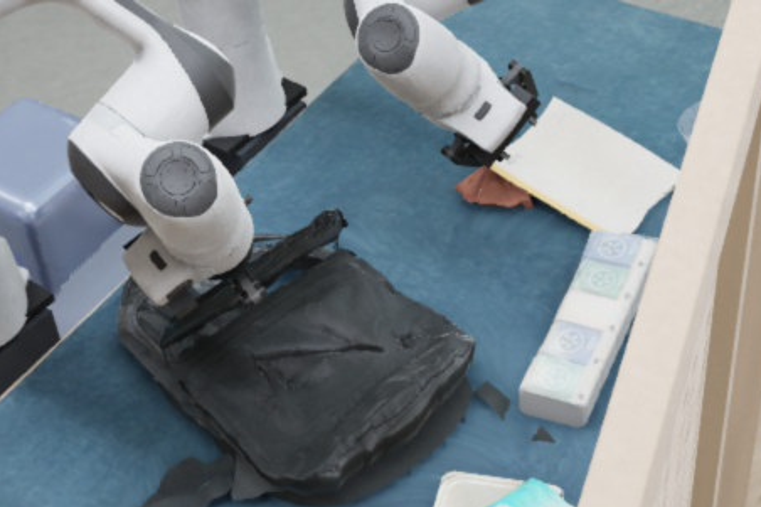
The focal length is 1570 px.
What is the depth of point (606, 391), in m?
1.774
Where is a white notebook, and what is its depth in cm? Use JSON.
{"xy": [554, 160], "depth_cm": 203.0}
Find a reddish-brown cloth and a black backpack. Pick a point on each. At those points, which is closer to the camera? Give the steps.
Reddish-brown cloth: at (485, 179), depth ≈ 203.4 cm
Black backpack: at (345, 359), depth ≈ 179.6 cm
Depths: 179.6 < 203.4
Closer to the camera: black backpack
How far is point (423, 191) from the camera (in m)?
2.054
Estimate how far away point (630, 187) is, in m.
1.994
